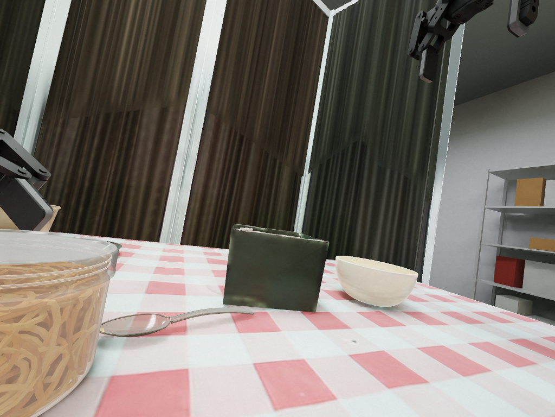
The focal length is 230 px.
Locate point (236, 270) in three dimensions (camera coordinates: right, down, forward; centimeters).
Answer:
(-4.4, 6.6, 24.7)

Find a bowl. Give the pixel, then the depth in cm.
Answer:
[360, 283], 31.3 cm

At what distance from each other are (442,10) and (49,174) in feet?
1.522

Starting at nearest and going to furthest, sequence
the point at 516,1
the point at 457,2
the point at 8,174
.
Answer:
the point at 8,174
the point at 516,1
the point at 457,2

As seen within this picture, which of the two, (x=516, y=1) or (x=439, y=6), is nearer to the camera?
(x=516, y=1)

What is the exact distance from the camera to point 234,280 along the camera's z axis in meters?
0.247

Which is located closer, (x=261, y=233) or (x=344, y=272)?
(x=261, y=233)

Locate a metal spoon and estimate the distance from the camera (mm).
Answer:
(137, 322), 176 mm

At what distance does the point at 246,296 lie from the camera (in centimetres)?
24.8

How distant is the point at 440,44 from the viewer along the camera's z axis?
310 mm

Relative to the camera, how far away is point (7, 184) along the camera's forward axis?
0.170m

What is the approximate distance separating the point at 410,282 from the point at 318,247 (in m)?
0.145

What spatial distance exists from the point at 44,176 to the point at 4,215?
0.281 meters

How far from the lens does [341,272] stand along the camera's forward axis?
339 millimetres

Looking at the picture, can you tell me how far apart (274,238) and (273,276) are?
0.138ft

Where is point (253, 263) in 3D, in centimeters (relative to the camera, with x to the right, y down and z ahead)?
(-2.6, 5.9, 25.1)

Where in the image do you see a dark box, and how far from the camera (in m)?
[277, 284], 0.255 m

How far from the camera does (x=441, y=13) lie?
0.945 ft

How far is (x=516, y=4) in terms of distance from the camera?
221 mm

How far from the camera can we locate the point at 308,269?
26.2cm
